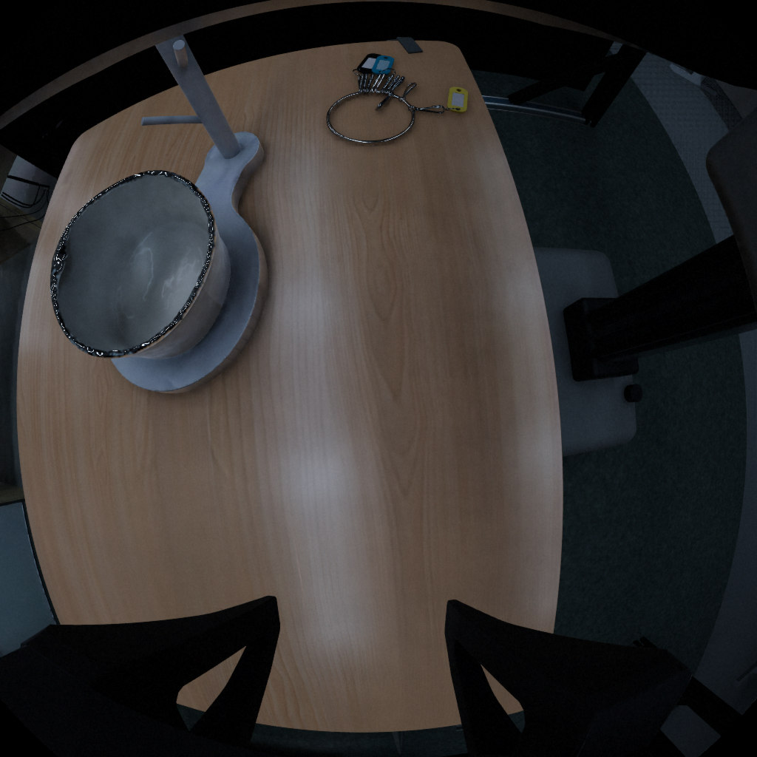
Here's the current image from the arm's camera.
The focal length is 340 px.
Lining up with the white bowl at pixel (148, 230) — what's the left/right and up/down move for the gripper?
left 188 mm, up 209 mm
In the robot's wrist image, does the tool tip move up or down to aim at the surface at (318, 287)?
up
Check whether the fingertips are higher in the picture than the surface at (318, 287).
no
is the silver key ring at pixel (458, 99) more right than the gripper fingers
yes
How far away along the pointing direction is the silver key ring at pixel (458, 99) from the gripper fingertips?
around 161 mm
